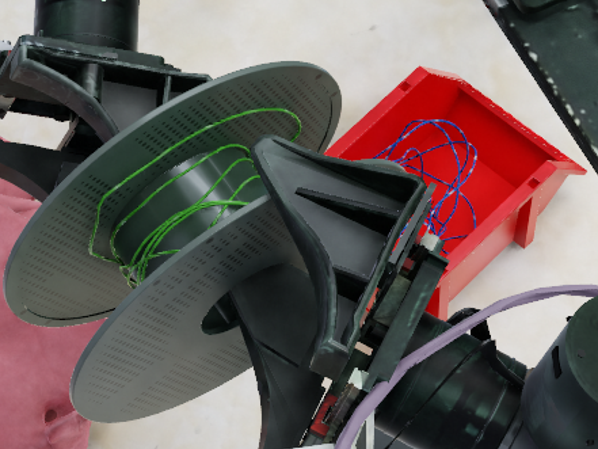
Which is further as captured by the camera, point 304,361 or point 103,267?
point 103,267

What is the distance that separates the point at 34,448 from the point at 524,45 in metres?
0.46

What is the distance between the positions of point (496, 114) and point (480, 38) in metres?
0.10

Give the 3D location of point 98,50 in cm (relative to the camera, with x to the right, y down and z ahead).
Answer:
(-10.1, -8.7, 86.8)

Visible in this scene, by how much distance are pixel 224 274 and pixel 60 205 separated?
3.26 inches

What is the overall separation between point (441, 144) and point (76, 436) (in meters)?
0.33

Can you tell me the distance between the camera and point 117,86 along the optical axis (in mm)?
885

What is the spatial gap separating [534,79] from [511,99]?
0.04 meters

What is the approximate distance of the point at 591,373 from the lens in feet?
2.25

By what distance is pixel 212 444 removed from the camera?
1125 millimetres

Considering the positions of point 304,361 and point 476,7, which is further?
point 476,7

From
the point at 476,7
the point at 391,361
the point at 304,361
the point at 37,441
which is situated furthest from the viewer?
the point at 476,7

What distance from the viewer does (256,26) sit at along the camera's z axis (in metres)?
1.29

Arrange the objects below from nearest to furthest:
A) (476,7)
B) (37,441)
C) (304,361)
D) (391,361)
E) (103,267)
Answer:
(391,361)
(304,361)
(103,267)
(37,441)
(476,7)

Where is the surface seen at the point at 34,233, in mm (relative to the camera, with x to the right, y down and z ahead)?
(-124, 4, 808)

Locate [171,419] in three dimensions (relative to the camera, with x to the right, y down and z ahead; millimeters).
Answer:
(-84, 128, 1135)

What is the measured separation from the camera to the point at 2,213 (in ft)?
3.81

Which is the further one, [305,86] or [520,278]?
[520,278]

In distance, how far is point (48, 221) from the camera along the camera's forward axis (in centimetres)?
80.8

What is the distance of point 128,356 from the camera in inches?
32.29

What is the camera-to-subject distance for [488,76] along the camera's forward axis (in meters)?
1.26

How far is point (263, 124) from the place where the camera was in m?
0.86

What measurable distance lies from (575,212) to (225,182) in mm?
423
